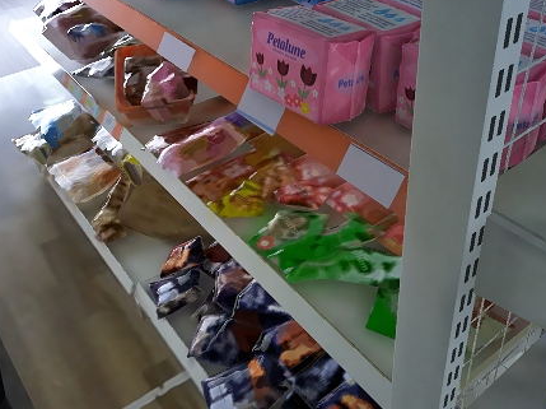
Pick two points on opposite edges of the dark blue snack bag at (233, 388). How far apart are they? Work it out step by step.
Actual span ~ 16.9 cm
Endpoints: (206, 402), (276, 368)
Span in pixels = sqrt((276 - 206)**2 + (402 - 368)**2) = 78 px
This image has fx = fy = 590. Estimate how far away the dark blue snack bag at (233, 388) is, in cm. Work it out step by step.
Depth = focal length * actual span / span in pixels = 590 * 16.9 / 78 = 127.8 cm
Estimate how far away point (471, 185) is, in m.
0.41
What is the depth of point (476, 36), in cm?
35.8
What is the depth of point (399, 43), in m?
0.65
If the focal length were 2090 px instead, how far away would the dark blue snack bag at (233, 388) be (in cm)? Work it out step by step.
Depth = focal length * actual span / span in pixels = 2090 * 16.9 / 78 = 452.8 cm
